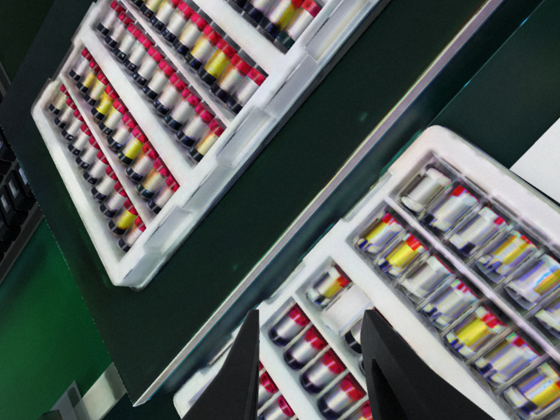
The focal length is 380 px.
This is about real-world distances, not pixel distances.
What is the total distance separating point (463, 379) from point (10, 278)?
0.647 metres

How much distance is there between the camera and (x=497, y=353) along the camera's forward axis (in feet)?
0.815

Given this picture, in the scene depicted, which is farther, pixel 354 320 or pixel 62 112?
pixel 62 112

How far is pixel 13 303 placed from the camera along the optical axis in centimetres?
58.6

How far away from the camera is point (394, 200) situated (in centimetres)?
29.2

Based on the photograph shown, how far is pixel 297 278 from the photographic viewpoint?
12.56 inches

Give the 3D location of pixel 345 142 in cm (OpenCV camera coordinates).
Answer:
(4.4, -4.6, 26.1)

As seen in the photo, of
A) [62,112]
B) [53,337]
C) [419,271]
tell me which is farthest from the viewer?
[53,337]

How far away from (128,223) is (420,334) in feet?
0.833

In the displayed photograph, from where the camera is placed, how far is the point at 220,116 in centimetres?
28.7

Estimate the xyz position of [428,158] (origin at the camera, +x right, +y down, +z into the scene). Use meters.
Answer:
(0.108, -0.038, 0.283)

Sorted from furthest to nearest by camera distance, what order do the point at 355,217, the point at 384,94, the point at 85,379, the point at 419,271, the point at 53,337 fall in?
the point at 53,337 > the point at 85,379 > the point at 355,217 > the point at 419,271 > the point at 384,94

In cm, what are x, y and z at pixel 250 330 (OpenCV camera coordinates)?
(-0.9, 3.5, 11.1)

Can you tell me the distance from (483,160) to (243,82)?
0.176 metres

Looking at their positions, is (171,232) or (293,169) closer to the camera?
(293,169)

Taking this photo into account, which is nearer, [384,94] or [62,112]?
[384,94]

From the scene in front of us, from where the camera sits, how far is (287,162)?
0.282 meters

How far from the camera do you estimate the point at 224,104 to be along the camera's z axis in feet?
0.991

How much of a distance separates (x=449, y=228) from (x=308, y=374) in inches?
6.18

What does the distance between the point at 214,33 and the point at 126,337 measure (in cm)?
27.5

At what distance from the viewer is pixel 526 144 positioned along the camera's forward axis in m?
0.270

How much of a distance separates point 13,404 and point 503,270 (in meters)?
0.663

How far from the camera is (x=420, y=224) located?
283mm
